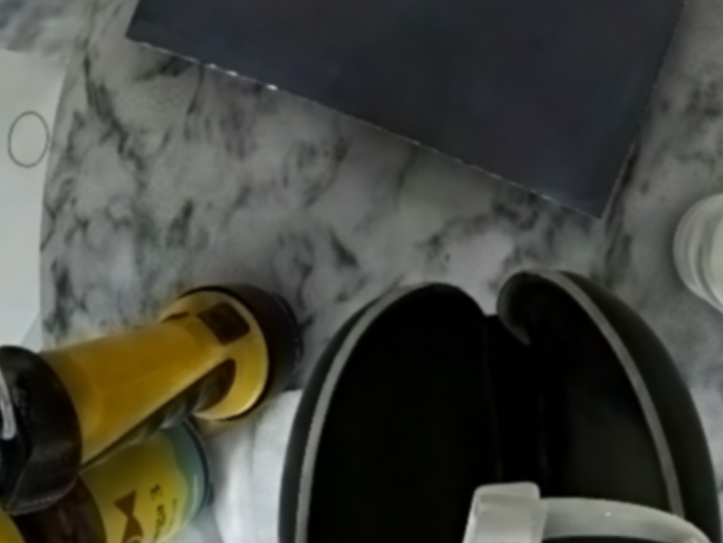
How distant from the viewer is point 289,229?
1.257ft

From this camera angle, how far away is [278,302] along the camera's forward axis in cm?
36.7

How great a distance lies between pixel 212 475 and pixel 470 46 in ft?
0.897

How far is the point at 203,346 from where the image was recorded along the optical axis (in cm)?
30.5

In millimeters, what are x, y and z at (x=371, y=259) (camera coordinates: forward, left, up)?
(370, -5, 6)

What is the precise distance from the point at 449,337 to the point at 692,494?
0.274 feet

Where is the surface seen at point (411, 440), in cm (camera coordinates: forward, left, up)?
(21.4, -1.4, -5.1)

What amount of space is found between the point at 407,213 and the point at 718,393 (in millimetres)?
178

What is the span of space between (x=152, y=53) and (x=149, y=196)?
0.274 feet

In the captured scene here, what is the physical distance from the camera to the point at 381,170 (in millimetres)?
365

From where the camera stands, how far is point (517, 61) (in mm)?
313

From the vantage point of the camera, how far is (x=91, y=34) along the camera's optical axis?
0.419 meters

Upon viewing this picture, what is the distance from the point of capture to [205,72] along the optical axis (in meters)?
0.394

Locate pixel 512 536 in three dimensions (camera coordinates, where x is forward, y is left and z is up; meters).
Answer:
(0.088, -0.019, -0.034)

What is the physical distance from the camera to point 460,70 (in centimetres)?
32.0

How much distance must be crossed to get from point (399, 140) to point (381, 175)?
0.065ft

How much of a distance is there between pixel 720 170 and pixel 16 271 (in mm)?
576

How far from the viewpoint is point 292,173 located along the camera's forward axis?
0.381 metres
